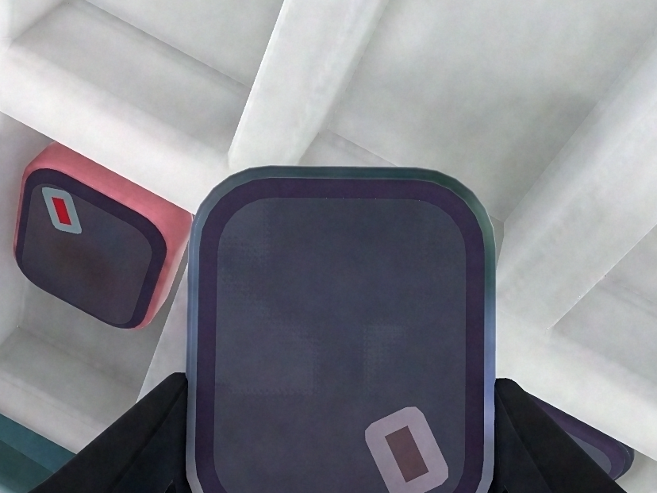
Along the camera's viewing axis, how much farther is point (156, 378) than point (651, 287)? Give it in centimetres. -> 5.0
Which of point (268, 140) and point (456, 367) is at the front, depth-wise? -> point (456, 367)
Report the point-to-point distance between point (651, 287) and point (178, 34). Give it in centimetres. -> 11.6
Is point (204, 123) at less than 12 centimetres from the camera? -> No.
